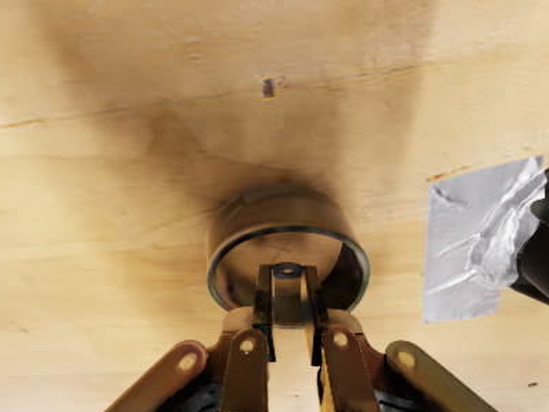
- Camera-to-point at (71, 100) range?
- 9.2cm
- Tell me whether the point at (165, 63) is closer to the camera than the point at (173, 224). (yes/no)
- Yes
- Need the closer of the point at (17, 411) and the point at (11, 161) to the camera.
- The point at (11, 161)
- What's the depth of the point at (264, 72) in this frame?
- 8.7cm
